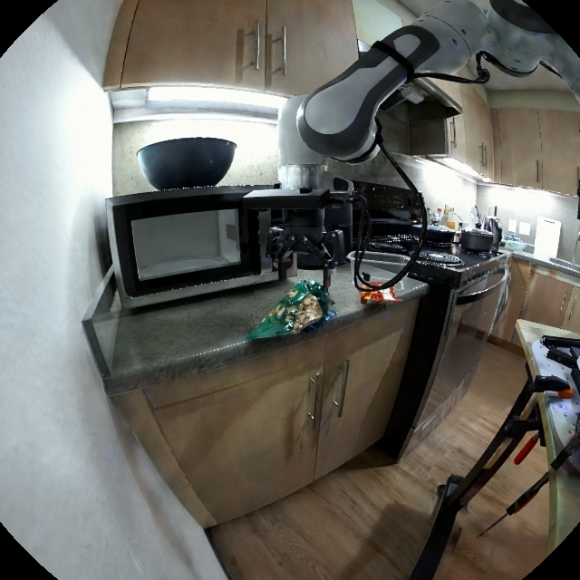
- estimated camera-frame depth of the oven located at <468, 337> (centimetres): 87.5
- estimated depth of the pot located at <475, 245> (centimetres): 97.7
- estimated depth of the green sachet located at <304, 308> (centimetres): 45.1
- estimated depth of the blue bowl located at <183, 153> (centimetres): 50.5
